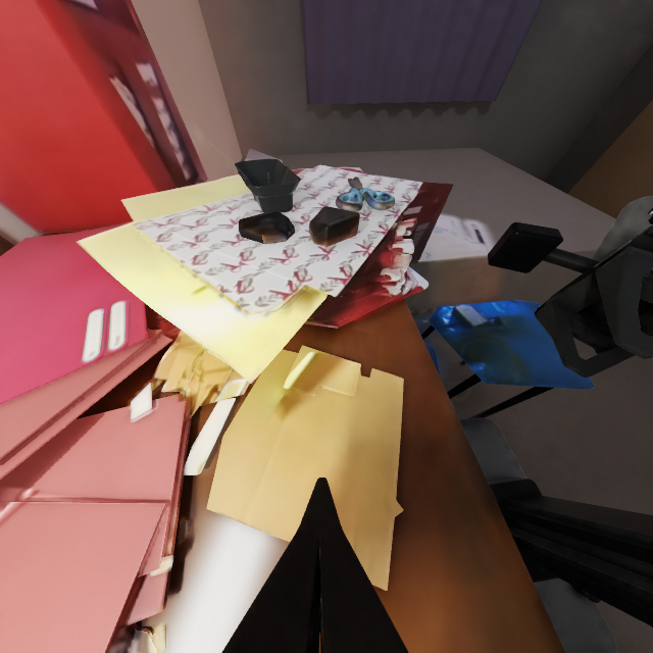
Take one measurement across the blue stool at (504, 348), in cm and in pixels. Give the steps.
True size: about 31.6 cm
Opposite edges: (492, 302), (519, 402)
Size in the image = sqrt((519 - 492)^2 + (402 - 302)^2) = 104 px
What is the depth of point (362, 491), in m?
0.127
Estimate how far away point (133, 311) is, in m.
0.192
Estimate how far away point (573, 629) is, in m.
0.410
